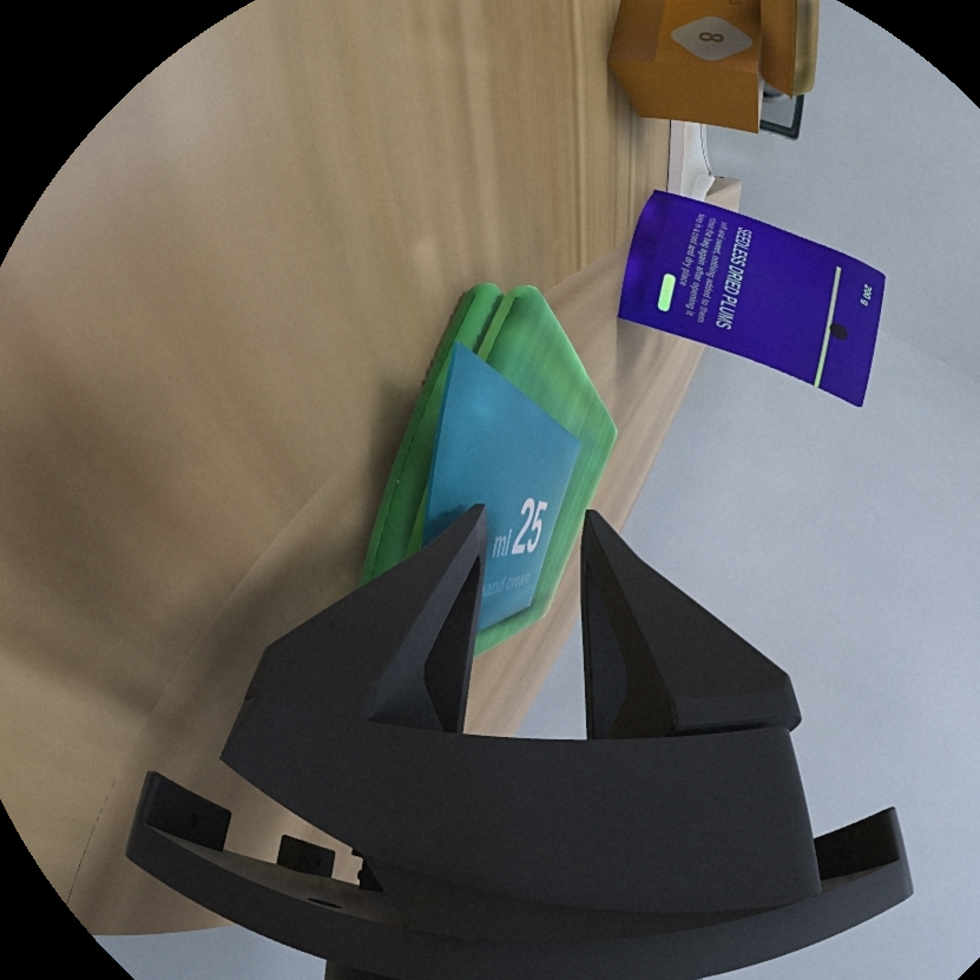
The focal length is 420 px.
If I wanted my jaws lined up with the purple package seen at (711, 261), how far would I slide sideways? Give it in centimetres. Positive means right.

11.8

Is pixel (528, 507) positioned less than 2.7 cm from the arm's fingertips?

no

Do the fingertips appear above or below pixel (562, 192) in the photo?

below

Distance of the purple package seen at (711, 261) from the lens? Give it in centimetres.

24.0

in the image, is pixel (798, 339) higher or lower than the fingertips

higher

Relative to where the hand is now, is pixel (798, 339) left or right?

right

